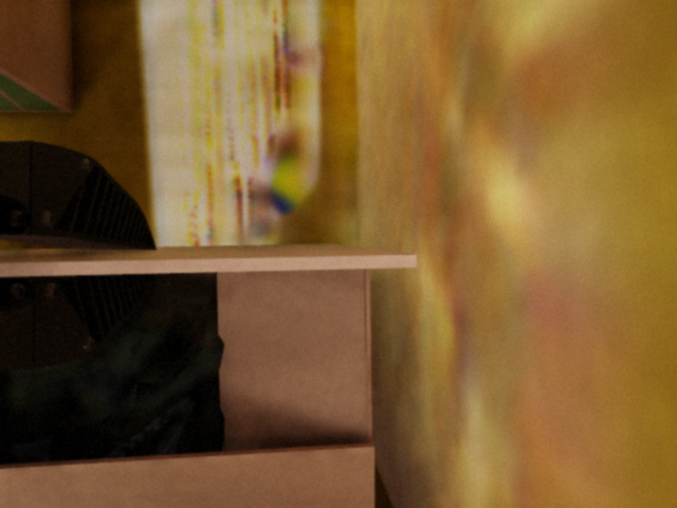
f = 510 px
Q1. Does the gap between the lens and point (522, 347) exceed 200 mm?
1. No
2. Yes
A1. 1

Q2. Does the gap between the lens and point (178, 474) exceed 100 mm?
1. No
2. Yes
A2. 2

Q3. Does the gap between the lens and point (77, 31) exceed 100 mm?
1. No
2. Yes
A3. 2

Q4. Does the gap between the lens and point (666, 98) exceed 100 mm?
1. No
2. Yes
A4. 1

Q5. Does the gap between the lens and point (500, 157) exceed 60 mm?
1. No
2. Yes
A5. 2

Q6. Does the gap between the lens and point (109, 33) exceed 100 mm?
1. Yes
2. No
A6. 1

